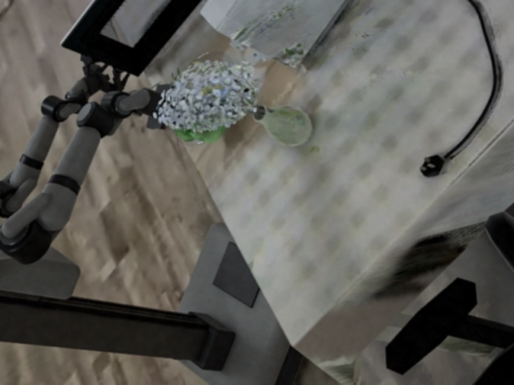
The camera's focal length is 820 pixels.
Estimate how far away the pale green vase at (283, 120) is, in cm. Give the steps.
Actual span: about 8.2 cm
Edge pixels: (271, 136), (296, 107)
Span in pixels = sqrt((296 - 271)^2 + (136 - 107)^2) = 38 px
Distance = focal length * actual span / span in pixels = 820 * 8.2 / 38 = 176.9 cm
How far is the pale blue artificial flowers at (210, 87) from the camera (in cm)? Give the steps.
Actual span: about 13.4 cm
Edge pixels: (210, 62), (211, 130)
Span in pixels = sqrt((211 - 210)^2 + (130 - 62)^2) = 68 px
Distance = focal length * actual span / span in pixels = 820 * 13.4 / 68 = 161.6 cm
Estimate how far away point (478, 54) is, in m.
1.54
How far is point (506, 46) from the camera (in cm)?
150.5
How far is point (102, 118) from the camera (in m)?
1.71
